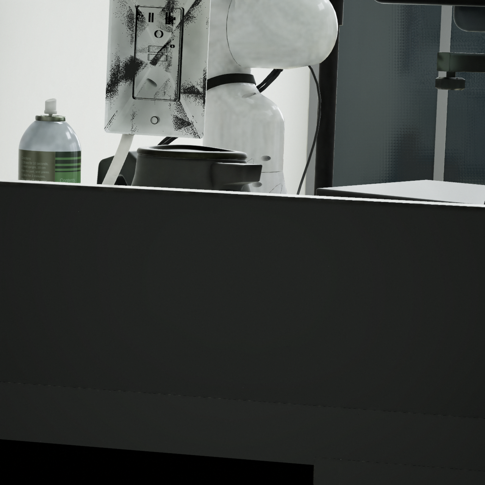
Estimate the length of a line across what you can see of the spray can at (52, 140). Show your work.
Actual size ≈ 6.1 cm
Edges: (20, 139), (79, 141)
Size in the image = √((79 - 20)² + (141 - 139)²) = 59 px
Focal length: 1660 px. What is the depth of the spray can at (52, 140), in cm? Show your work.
Distance from the camera = focal length × actual size / size in the image = 1660 × 6.1 / 59 = 171.6 cm
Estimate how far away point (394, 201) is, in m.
1.19
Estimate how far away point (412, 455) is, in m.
1.20
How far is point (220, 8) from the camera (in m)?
2.20
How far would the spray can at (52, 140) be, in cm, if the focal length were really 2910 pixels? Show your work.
Distance from the camera = focal length × actual size / size in the image = 2910 × 6.1 / 59 = 300.9 cm
